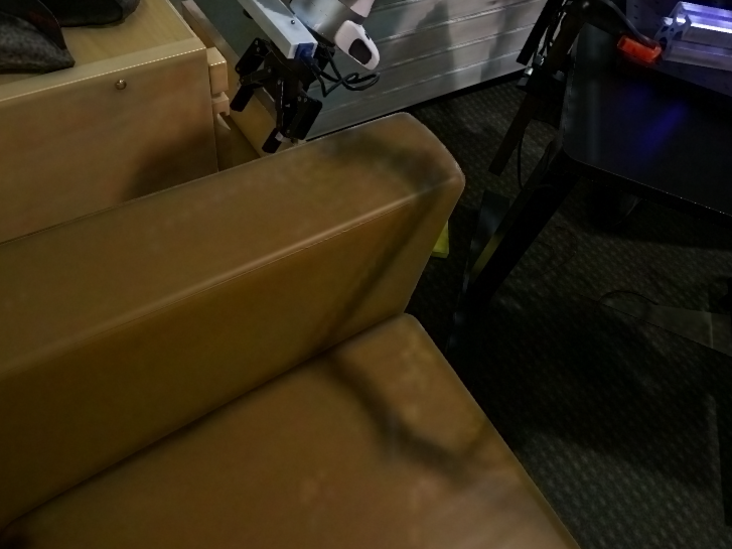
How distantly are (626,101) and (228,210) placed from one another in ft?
1.333

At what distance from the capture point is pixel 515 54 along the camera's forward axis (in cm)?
142.6

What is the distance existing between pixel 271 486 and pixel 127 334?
0.257 m

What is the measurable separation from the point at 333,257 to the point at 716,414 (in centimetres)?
116.5

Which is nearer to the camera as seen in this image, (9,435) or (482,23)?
(9,435)

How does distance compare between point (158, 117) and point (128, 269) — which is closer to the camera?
point (128, 269)

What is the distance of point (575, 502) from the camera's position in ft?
3.482

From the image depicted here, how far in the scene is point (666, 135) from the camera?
1.694 feet

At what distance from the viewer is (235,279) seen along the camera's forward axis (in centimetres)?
41.7

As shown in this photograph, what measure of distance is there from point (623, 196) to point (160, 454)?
1.346 meters

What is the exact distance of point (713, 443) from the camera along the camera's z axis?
3.872 feet

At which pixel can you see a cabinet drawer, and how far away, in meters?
(218,105), 0.546 meters

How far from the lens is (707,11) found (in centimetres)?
54.0

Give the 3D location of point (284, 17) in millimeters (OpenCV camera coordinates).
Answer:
(-94, -296, 615)

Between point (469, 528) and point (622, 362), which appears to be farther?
point (622, 362)

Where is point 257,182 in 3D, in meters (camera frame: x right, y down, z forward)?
(-0.094, -0.079, 0.460)

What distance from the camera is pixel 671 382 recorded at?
1.246m

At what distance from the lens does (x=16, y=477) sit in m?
0.486
